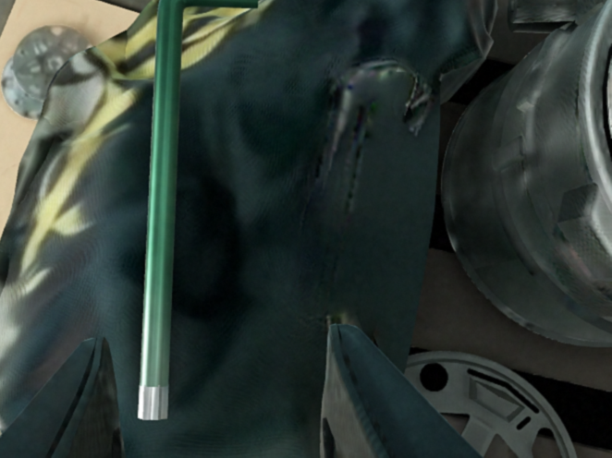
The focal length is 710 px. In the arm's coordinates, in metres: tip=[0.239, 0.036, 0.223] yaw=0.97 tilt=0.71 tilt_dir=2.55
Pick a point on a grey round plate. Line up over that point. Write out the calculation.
Grey round plate: pixel (492, 407)
Going straight down, the gripper lands at: (227, 335)
Error right in the image ≈ 0.095 m
Error up in the image ≈ -0.034 m
Image right, in the arm's axes = (cos(yaw), sin(yaw)) = (cos(0.97), sin(0.97)) = (0.565, 0.825)
Image up, in the arm's axes = (-sin(yaw), cos(yaw)) = (-0.825, 0.565)
Move = error right × image right + error up × image up = 0.095 × (0.565, 0.825) + (-0.034) × (-0.825, 0.565) = (0.082, 0.059) m
Goal = tip + move = (0.239, 0.036) + (0.082, 0.059) = (0.321, 0.095) m
Distance to move = √(0.082² + 0.059²) = 0.101 m
Lined up to begin with (within 0.02 m)? 0.101 ≥ 0.02, so no
